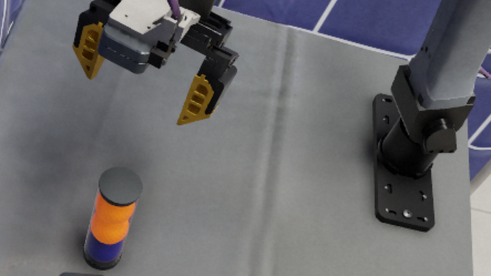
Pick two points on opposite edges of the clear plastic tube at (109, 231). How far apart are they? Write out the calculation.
Physical size: about 4.0 cm
Endpoints: (88, 226), (126, 236)
Size in the image = sqrt((126 - 88)^2 + (236 - 226)^2) = 39 px
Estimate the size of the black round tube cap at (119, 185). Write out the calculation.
Physical size: about 4.2 cm
Endpoints: (98, 185), (142, 185)
Size in the image = 142 - 98 = 44 px
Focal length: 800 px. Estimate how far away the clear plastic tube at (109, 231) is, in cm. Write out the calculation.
Distance = focal length * physical size / size in the image = 800 * 4.0 / 39 = 82.1 cm
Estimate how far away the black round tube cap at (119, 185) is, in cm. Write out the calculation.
Distance = focal length * physical size / size in the image = 800 * 4.2 / 44 = 76.4 cm
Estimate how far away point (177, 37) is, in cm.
59.9
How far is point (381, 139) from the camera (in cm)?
100.8
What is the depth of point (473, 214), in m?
1.94
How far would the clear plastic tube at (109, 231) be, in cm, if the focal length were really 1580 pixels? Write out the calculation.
Distance = focal length * physical size / size in the image = 1580 * 4.0 / 39 = 162.1 cm
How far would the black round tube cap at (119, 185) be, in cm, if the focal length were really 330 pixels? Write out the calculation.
Distance = focal length * physical size / size in the image = 330 * 4.2 / 44 = 31.5 cm
